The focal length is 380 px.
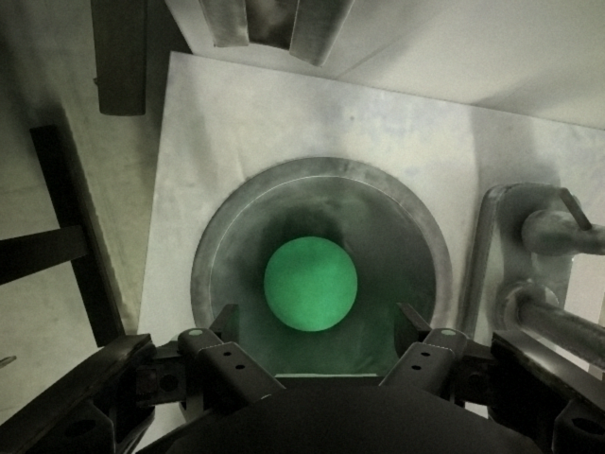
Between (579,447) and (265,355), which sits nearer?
(579,447)

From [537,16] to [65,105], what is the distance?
1.187 metres

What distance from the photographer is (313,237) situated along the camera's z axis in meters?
0.257

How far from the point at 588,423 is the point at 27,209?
1.277 meters

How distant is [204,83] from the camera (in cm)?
21.8

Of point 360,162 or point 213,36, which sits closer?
point 213,36

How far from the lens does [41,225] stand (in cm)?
105.7

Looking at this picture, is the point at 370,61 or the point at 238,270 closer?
the point at 370,61

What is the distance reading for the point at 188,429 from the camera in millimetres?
81

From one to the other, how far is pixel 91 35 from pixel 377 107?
3.587 ft

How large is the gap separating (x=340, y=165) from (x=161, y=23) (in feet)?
3.400

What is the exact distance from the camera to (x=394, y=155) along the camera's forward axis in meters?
0.233

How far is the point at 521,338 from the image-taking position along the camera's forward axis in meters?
0.120

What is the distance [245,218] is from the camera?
243 mm

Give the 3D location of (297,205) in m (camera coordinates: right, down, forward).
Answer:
(-0.004, -0.015, 0.266)

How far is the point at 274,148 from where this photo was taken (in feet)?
0.740

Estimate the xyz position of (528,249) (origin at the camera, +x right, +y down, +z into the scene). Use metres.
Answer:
(0.135, 0.013, 0.224)
